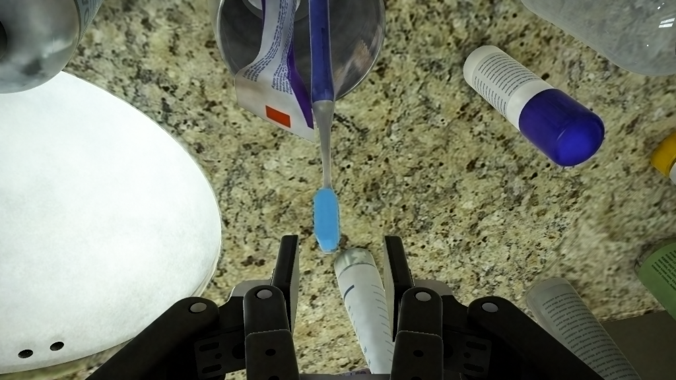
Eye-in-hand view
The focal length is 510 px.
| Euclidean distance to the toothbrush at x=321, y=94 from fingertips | 0.09 metres. |
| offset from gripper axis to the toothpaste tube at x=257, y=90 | Left 0.04 metres; up 0.05 metres. |
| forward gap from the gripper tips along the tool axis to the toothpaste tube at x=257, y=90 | 0.06 metres. |
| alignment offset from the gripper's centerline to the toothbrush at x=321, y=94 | Left 0.01 metres; up 0.05 metres. |
